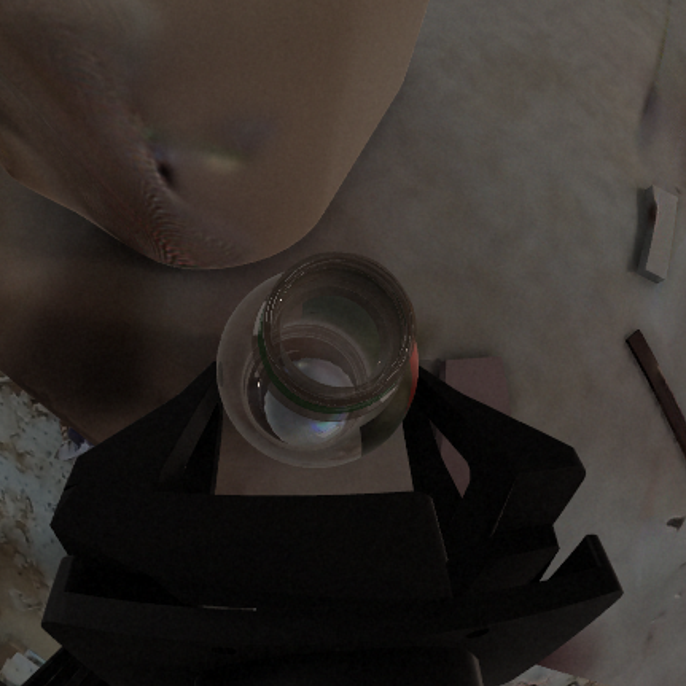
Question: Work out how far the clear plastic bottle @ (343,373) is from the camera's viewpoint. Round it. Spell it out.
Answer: twenty-seven centimetres

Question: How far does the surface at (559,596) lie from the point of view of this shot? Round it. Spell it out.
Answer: seven centimetres

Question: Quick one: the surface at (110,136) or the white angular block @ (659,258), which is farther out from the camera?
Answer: the white angular block @ (659,258)

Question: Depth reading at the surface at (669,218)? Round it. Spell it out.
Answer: thirty-five centimetres

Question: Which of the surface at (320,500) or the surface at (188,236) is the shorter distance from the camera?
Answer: the surface at (320,500)

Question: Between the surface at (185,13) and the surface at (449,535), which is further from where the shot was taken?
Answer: the surface at (449,535)

